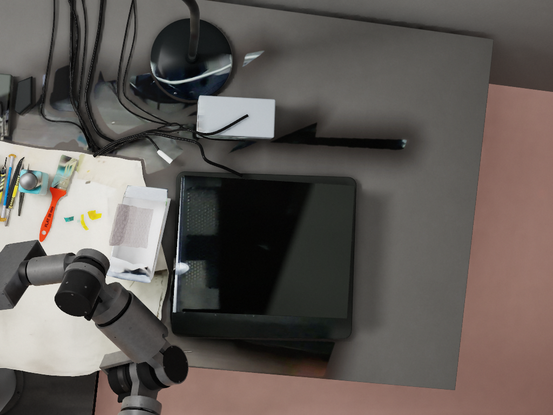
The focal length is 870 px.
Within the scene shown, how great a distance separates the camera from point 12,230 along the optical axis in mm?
1966

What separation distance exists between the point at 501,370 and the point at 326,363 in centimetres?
105.9

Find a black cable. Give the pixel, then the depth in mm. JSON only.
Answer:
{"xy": [237, 120], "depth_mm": 1902}

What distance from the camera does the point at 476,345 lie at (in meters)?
2.881

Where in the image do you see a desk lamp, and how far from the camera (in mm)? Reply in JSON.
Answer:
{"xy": [203, 48], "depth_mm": 1979}

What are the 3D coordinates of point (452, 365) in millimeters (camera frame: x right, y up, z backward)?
(421, -377, -2092)

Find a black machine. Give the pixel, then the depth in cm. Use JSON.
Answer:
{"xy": [289, 241], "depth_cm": 193.8}

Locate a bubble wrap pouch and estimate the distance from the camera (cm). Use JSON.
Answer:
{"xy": [123, 226], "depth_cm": 185.7}

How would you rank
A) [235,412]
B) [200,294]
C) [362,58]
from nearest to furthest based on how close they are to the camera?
[200,294] → [362,58] → [235,412]

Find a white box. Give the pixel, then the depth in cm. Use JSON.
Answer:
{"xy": [221, 116], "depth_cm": 190.5}

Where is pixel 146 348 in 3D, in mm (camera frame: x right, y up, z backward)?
(-231, -251, -1555)

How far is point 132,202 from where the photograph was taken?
199.2 cm

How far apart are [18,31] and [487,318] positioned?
1750 millimetres

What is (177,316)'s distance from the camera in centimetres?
199.7

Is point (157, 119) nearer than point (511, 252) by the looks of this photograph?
Yes

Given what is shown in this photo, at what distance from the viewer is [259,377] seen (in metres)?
2.801

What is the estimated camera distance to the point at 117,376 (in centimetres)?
165.7

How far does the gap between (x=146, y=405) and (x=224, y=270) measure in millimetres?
417

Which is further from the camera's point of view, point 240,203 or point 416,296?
point 416,296

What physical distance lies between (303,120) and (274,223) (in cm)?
27.0

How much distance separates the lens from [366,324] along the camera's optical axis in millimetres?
2066

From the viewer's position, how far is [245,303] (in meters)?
1.929
